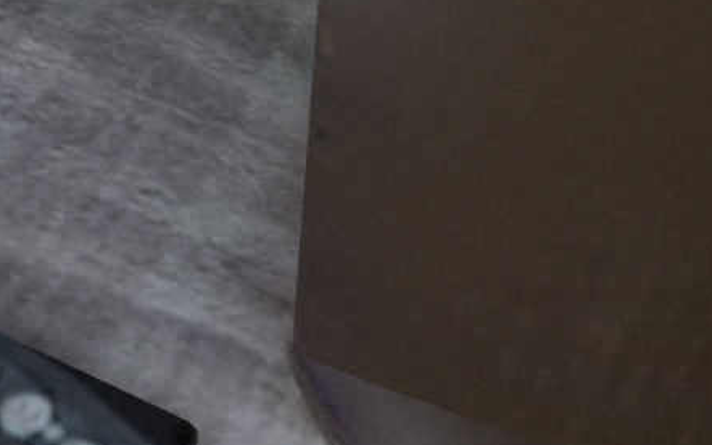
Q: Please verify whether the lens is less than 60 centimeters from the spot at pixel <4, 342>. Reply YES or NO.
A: YES
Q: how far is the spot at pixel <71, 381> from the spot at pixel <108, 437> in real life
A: 1.3 centimeters
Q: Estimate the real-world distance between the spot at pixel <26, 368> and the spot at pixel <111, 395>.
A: 1.5 centimeters
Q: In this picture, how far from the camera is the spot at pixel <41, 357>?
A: 31.3 centimeters
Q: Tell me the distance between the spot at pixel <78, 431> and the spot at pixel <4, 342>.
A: 2.2 centimeters
